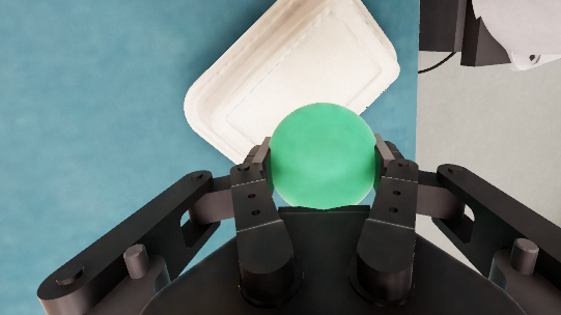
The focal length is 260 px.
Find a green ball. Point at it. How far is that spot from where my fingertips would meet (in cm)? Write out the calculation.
Where the fingertips would meet: at (322, 153), depth ~ 15.3 cm
Green ball: at (326, 138), depth ~ 11.9 cm
Ahead = object depth - fingertip depth = 11.9 - 15.3 = -3.4 cm
Right of the fingertips ~ 0.0 cm
Down from the fingertips ~ -1.0 cm
Straight-line distance = sqrt(ahead**2 + right**2 + down**2) = sqrt((-3.4)**2 + 0.0**2 + (-1.0)**2) = 3.5 cm
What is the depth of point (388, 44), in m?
0.237
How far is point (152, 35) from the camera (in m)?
0.218
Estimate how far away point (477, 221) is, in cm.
8.5
